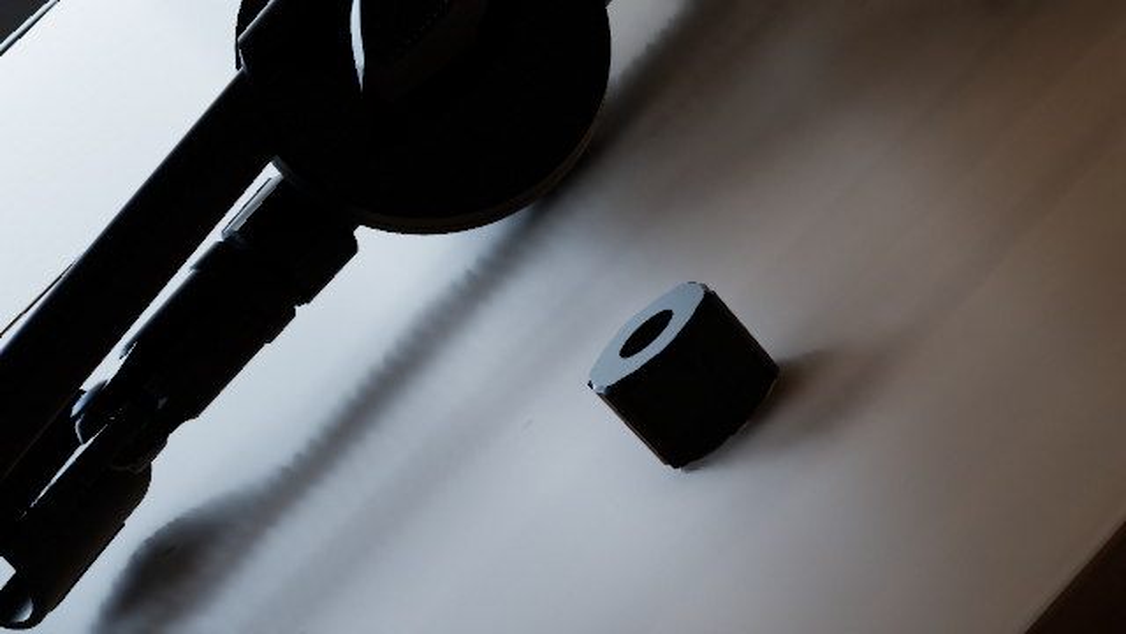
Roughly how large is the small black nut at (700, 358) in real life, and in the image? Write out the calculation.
Physical size ≈ 2.0 cm
Edge pixels: (629, 428), (740, 321)
Size in pixels = sqrt((740 - 629)^2 + (428 - 321)^2) = 154 px
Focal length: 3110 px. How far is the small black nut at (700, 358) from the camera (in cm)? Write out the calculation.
Depth = focal length * physical size / size in pixels = 3110 * 2.0 / 154 = 40.4 cm
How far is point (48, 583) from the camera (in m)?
0.550
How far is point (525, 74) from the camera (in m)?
0.570
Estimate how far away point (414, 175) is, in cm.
56.3
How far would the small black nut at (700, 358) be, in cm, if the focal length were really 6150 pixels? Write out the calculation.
Depth = focal length * physical size / size in pixels = 6150 * 2.0 / 154 = 79.9 cm
